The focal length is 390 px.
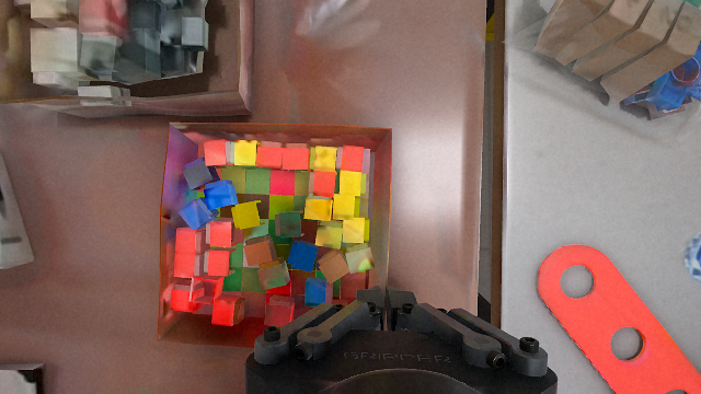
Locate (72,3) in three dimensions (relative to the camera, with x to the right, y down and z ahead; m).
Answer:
(-0.149, -0.104, 0.207)

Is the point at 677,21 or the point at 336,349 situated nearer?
the point at 336,349

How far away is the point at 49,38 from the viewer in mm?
202

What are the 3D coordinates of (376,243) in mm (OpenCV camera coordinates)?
(16, 30, 244)

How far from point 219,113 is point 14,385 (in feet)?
0.763

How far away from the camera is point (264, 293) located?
0.795ft

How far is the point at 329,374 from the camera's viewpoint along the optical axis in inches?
4.30

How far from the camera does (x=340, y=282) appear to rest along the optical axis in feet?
0.789

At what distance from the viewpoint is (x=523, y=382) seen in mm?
108

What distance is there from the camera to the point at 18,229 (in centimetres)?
26.4

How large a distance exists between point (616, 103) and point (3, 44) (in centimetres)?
35.7

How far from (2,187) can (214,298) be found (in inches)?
6.77

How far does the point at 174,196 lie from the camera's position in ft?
0.766

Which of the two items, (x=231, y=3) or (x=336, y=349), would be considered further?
(x=231, y=3)

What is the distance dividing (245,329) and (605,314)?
232 millimetres

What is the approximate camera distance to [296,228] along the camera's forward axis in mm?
229

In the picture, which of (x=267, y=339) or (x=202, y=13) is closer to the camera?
(x=267, y=339)

